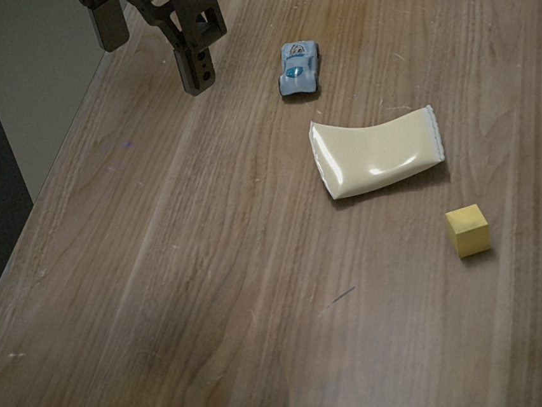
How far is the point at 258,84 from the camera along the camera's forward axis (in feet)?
3.920

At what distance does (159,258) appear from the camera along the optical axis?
1.049 metres

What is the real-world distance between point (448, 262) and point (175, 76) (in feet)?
1.179

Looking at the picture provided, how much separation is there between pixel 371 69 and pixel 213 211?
8.27 inches

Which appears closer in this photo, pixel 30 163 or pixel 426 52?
pixel 426 52

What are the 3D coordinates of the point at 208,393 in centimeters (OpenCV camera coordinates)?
(-4.4, 13.2, 93.7)

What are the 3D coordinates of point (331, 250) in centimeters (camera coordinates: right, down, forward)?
(4.6, 3.6, 102.1)

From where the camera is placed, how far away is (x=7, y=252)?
1.595 meters

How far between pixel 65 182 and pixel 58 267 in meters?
0.103

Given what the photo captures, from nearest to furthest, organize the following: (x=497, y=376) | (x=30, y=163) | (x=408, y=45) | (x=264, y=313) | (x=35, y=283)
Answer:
1. (x=497, y=376)
2. (x=264, y=313)
3. (x=35, y=283)
4. (x=408, y=45)
5. (x=30, y=163)

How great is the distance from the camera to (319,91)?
1.171 metres

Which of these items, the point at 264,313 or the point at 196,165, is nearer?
the point at 264,313

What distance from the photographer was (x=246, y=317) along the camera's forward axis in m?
0.985

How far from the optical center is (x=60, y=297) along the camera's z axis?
103.6cm

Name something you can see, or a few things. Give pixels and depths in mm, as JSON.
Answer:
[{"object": "yellow block", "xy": [476, 233], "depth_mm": 978}, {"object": "toy car", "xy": [307, 60], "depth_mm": 1175}]

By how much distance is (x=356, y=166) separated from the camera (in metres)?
1.061

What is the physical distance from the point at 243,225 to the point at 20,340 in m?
0.194

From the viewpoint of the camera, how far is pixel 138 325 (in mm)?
998
